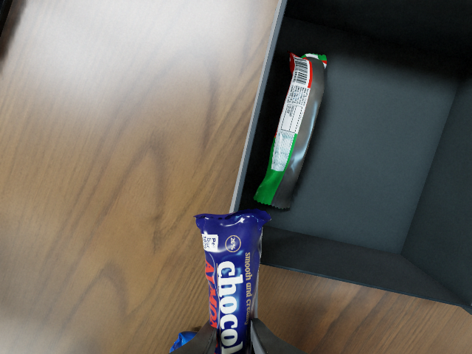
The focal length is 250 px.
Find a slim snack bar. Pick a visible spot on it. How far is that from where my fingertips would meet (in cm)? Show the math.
Where the fingertips would meet: at (234, 328), depth ≈ 14.3 cm
Slim snack bar: at (279, 178), depth ≈ 21.5 cm
Forward = object depth - fingertip depth = 21.5 - 14.3 = 7.2 cm
Right of the fingertips ≈ 3.9 cm
Down from the fingertips ≈ -8.5 cm
Distance = √(forward² + right² + down²) = √(7.2² + 3.9² + (-8.5)²) = 11.8 cm
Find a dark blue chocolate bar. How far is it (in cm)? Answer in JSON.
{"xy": [226, 272], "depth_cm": 12.1}
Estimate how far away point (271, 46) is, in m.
0.150
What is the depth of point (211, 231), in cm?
12.2
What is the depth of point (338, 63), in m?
0.223
